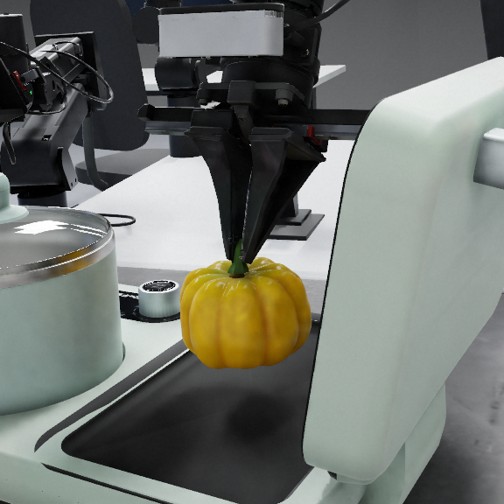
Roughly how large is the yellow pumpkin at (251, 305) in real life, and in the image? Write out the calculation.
True span ~ 8.1 cm
Endpoints: (188, 349), (298, 274)
Apparent span = sqrt((298 - 188)**2 + (349 - 274)**2) = 133 px
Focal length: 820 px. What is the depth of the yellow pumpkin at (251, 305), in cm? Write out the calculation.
Distance = focal length * true span / apparent span = 820 * 8.1 / 133 = 49.9 cm
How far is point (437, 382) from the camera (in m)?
0.43
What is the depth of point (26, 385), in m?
0.50
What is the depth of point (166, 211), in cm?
116.2
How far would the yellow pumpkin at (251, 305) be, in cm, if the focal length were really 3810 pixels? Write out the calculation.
Distance = focal length * true span / apparent span = 3810 * 8.1 / 133 = 232.0 cm
